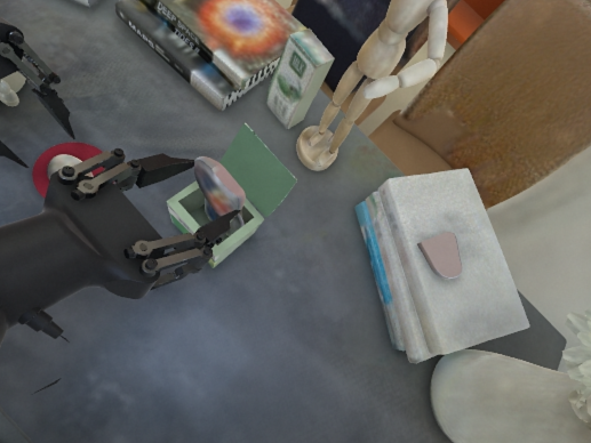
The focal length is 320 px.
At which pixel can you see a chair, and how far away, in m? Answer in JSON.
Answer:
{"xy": [536, 72], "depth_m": 0.761}

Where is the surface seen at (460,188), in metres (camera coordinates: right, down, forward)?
(0.240, -0.047, 0.457)

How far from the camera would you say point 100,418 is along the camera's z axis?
0.327 meters

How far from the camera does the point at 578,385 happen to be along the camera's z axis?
24.6 centimetres

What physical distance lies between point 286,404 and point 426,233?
280 millimetres

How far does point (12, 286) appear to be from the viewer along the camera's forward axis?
146mm

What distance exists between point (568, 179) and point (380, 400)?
93.6 centimetres

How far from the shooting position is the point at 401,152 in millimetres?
963

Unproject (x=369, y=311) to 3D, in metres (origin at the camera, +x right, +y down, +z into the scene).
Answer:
(0.106, 0.128, 0.447)

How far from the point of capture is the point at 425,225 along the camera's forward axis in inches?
16.52

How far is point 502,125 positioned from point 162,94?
862 mm

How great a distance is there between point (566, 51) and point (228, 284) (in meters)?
0.901

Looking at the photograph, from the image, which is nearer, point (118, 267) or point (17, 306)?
point (17, 306)

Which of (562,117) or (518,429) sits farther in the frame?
(562,117)

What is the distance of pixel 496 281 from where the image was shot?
42.3 centimetres

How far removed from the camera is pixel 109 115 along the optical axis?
1.412ft

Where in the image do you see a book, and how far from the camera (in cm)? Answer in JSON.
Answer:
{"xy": [232, 14], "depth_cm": 48.6}

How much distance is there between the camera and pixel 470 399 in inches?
14.59

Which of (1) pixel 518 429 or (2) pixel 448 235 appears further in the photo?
(2) pixel 448 235
